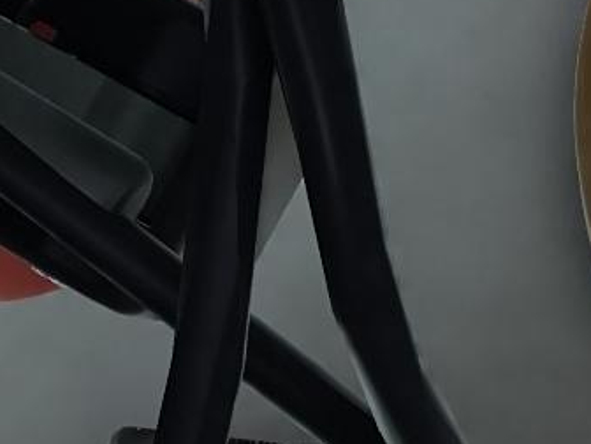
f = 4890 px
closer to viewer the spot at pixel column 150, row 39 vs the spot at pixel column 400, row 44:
the spot at pixel column 150, row 39
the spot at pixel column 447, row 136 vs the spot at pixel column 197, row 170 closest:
the spot at pixel column 197, row 170
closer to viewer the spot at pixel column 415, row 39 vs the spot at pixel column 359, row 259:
the spot at pixel column 359, row 259
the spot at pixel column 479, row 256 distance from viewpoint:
27 inches
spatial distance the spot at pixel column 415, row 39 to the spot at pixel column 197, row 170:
15 inches
